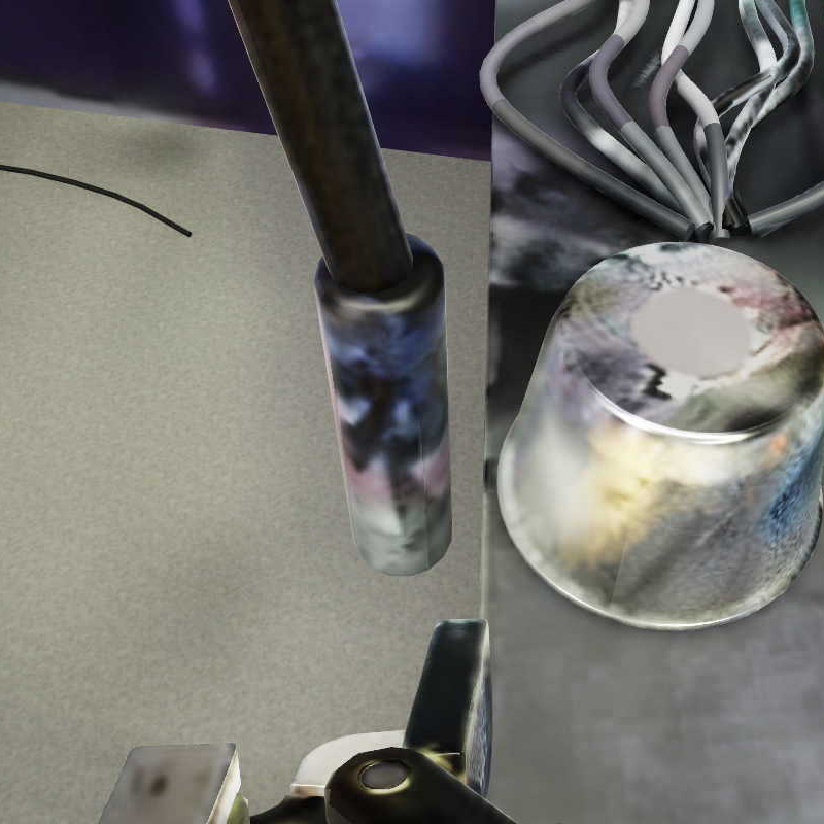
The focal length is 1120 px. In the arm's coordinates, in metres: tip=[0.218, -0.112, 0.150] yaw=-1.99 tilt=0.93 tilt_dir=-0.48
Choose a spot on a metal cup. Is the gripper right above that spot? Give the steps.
Metal cup: at (690, 462)
Where the gripper would land: (701, 814)
Gap right in the image ~ -0.007 m
Gap up in the image ~ 0.050 m
Image right, in the arm's axes = (cos(yaw), sin(yaw)) = (cos(-1.99), sin(-1.99)) = (-0.407, -0.913)
Image up, in the arm's axes = (-sin(yaw), cos(yaw)) = (0.913, -0.407)
Move = gap right * image right + gap up * image up = -0.007 * (-0.407, -0.913) + 0.050 * (0.913, -0.407) = (0.048, -0.014) m
New position = tip + move = (0.218, -0.112) + (0.048, -0.014) = (0.266, -0.126) m
Distance to move = sqrt(0.048**2 + (-0.014)**2) = 0.050 m
Lined up (within 0.02 m)? 0.050 >= 0.02, so no
